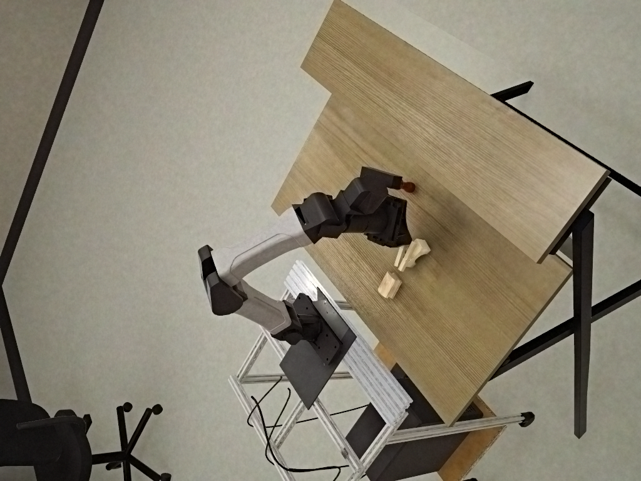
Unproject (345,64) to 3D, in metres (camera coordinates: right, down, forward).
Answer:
(0.057, -0.399, 1.383)

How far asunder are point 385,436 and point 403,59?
2.682 ft

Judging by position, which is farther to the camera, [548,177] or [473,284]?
[473,284]

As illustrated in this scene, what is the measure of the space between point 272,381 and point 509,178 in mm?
1097

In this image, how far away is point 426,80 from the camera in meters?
1.204

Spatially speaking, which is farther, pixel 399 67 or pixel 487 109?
pixel 399 67

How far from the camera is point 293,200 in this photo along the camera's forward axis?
166.5cm

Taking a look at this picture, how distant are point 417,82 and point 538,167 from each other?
332mm

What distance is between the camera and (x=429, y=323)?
128.6 centimetres

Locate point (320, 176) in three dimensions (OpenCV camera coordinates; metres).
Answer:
(-0.001, -0.168, 1.596)

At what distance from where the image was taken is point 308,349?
154.0 cm

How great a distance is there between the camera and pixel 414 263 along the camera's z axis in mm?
1326

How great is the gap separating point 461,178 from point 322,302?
1.796 ft

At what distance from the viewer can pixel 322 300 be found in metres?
1.525

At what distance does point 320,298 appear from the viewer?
153.2 cm

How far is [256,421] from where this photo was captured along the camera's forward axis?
5.467ft

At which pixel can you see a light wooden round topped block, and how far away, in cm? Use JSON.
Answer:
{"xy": [394, 281], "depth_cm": 133.9}

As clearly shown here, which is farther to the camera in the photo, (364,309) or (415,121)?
(364,309)
